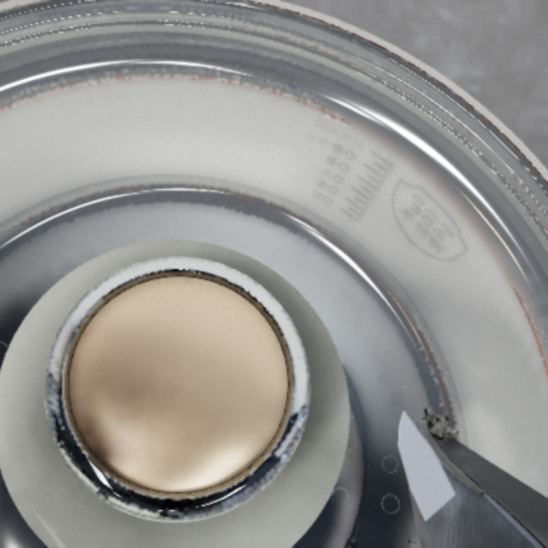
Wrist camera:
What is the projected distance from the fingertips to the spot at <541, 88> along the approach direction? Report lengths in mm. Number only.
268

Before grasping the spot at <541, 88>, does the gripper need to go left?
nope

